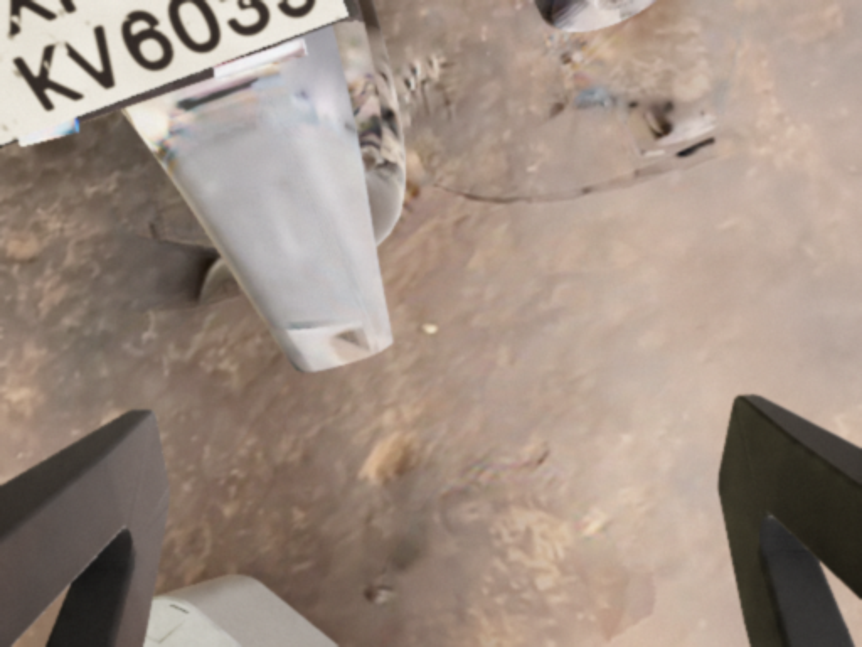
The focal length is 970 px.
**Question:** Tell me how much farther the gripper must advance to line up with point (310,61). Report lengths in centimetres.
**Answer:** 43.3cm

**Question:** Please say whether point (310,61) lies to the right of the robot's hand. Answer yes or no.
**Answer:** no

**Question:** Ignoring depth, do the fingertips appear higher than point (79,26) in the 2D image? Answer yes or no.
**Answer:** no

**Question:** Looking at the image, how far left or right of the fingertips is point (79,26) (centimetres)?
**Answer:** left: 16.7cm

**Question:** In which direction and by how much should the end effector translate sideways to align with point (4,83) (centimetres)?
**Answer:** left: 21.1cm

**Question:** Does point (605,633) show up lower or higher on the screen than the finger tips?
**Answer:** lower

